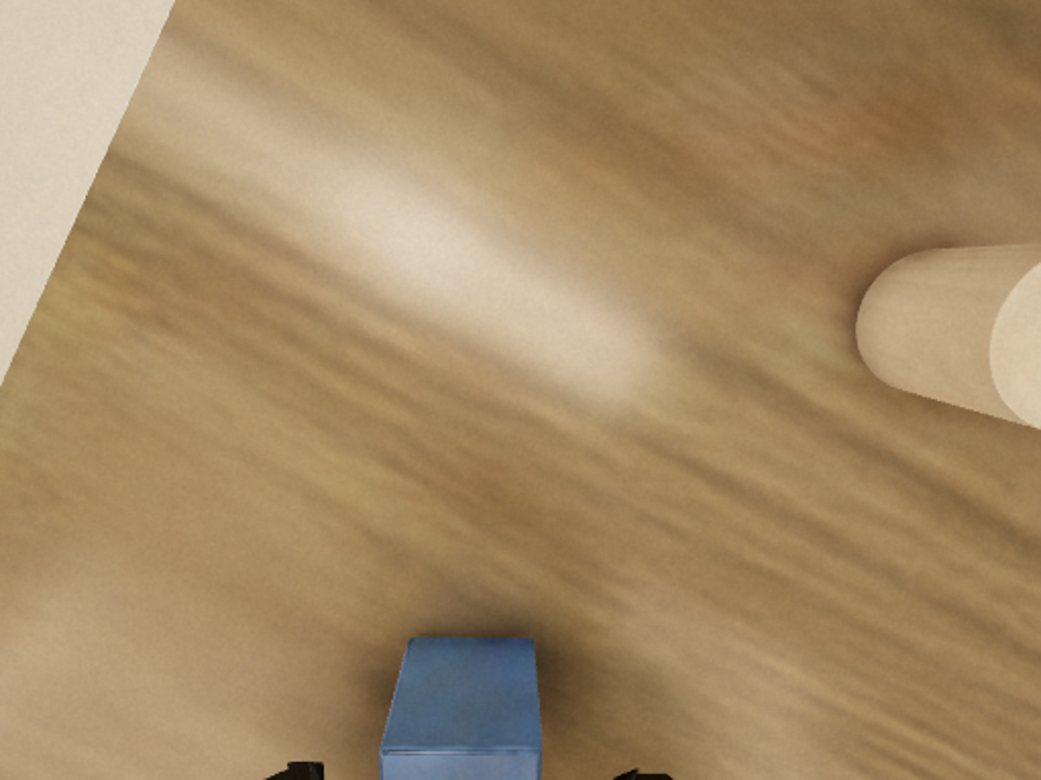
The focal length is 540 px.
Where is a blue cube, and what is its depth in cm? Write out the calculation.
Pixel: (479, 768)
Edges: (379, 764), (541, 764)
Span in pixels = 541 − 379 = 162 px
True span ≈ 2.8 cm
Distance = focal length × true span / span in pixels = 540 × 2.8 / 162 = 9.3 cm
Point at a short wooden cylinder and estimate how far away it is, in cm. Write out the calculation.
Pixel: (962, 314)
Edges: (1003, 244), (1003, 419)
Span in pixels = 419 − 244 = 175 px
True span ≈ 2.8 cm
Distance = focal length × true span / span in pixels = 540 × 2.8 / 175 = 8.6 cm
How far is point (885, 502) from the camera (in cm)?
11.5
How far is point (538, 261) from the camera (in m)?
0.107
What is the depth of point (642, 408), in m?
0.112
